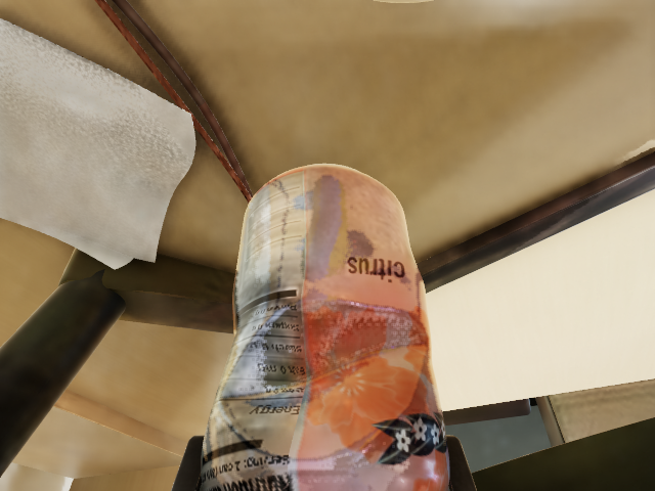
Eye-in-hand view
the keyboard cable at pixel 148,31 to the pink soda can at pixel 296,351 dist (mm) = 140
the pink soda can at pixel 296,351 distance to camera (mm) = 109
the keyboard cable at pixel 148,31/the reddish-brown cable at pixel 195,124 closer to camera = keyboard cable
more distant: pixel 546,366 or pixel 59,264 = pixel 546,366
sensor-to-pixel 156,425 distance (mm) = 516
distance from camera to pixel 456,418 (mm) = 1649
pixel 581,311 camera range (mm) = 325
more distant: pixel 635,362 or pixel 267,257 = pixel 635,362
